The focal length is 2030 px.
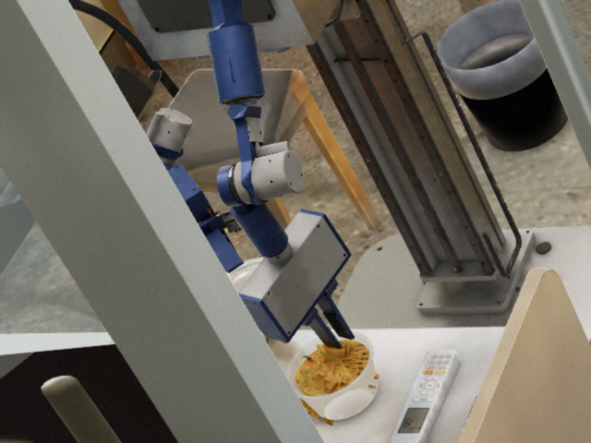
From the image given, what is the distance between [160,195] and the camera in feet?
5.80

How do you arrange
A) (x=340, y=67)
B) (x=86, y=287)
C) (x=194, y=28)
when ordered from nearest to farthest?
(x=86, y=287) < (x=194, y=28) < (x=340, y=67)

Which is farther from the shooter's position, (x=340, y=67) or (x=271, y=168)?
(x=340, y=67)

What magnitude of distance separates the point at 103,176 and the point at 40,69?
11.9 cm

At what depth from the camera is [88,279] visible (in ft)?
6.05

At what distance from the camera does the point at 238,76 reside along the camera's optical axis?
2496mm

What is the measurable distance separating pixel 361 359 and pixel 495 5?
5.967 ft

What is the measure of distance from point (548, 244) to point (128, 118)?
73.59 inches

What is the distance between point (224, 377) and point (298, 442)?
117 millimetres

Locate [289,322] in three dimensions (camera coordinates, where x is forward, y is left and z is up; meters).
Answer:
(2.611, 0.008, -0.130)

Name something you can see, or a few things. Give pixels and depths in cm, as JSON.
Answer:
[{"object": "white air conditioner remote", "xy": [432, 369], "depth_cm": 267.8}]

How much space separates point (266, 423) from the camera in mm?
1902

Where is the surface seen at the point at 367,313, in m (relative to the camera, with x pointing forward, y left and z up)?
(3.570, -0.127, -0.161)

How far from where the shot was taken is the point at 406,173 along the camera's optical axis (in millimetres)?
3334

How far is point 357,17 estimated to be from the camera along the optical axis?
3076 mm

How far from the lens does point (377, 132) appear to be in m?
3.34

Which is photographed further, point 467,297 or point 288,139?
point 288,139

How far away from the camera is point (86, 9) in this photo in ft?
14.54
